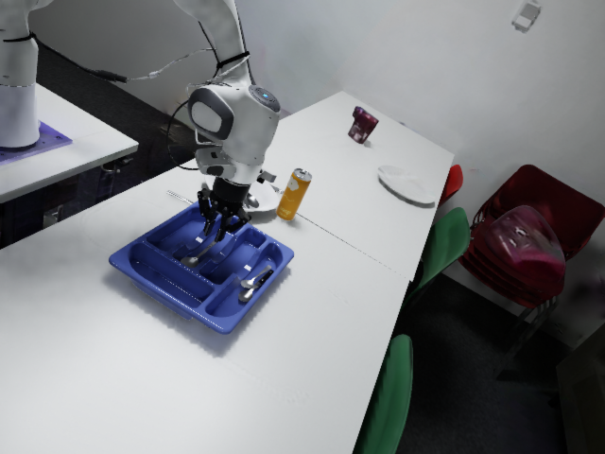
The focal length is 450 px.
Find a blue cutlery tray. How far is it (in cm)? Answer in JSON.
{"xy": [205, 290], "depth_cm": 91.6}
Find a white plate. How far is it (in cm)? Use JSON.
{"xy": [389, 174], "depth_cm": 186.6}
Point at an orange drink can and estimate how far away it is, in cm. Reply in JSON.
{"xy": [288, 203], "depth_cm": 126.1}
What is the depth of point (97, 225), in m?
0.99
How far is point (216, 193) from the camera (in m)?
0.93
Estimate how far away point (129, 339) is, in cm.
79.4
